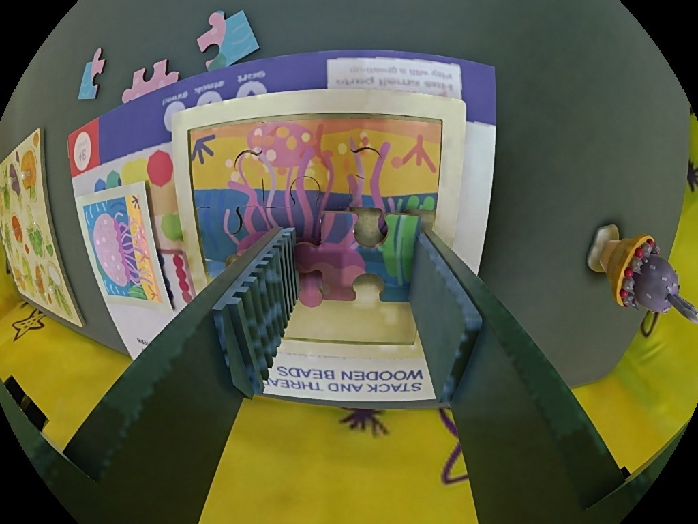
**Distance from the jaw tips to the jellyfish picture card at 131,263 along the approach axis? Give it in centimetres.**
1.3 cm in the pointing direction.

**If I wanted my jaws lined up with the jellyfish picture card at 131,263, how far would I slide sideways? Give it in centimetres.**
That's 11.7 cm left.

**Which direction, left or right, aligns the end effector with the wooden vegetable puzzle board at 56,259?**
Pretty sure it's left.

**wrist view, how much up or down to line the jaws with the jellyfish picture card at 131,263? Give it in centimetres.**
Target offset 0.8 cm down.

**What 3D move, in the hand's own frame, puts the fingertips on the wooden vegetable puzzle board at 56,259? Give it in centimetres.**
Move the gripper 30.7 cm left, 2.1 cm down and 4.5 cm forward.

